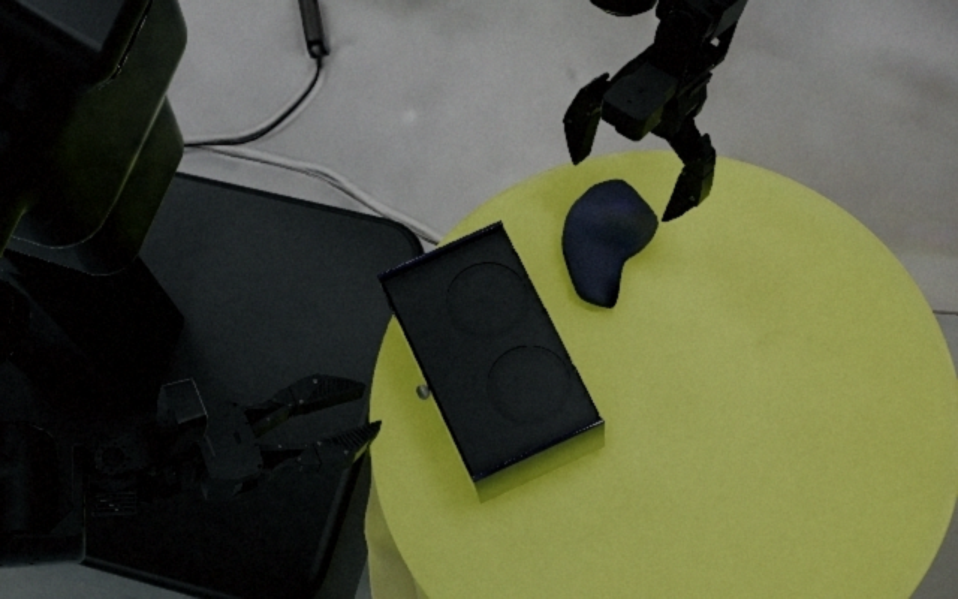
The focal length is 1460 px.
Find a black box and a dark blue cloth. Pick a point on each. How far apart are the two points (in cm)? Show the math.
Black box: at (526, 378), depth ≈ 146.0 cm
Dark blue cloth: at (620, 213), depth ≈ 153.5 cm
Offset in the image plane ≈ 19.8 cm
Depth offset = 153.5 − 146.0 = 7.5 cm
Straight-line distance = √(offset in the image plane² + depth offset²) = √(19.8² + 7.5²) = 21.2 cm
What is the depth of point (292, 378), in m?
1.974
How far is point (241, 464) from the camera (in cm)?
138.6
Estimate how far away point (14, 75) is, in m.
1.081
